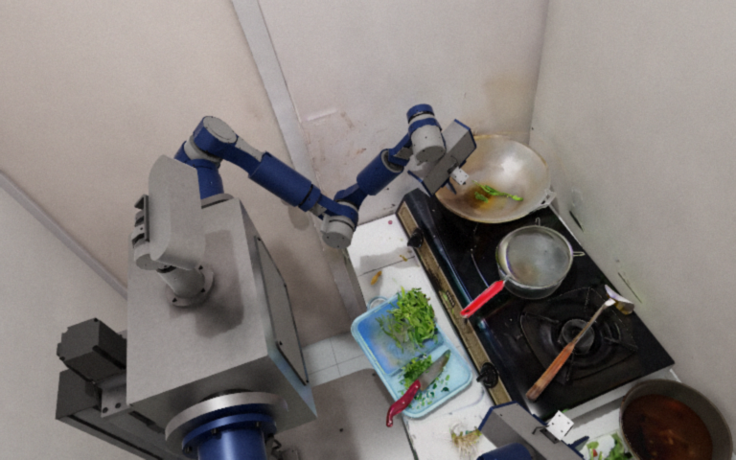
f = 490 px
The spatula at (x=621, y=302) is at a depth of 109.6 cm.
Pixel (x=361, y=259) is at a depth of 143.9 cm.
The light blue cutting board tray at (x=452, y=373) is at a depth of 119.1 cm.
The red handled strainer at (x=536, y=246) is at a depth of 116.5 cm.
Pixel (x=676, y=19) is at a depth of 79.1 cm.
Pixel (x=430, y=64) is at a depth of 115.1 cm.
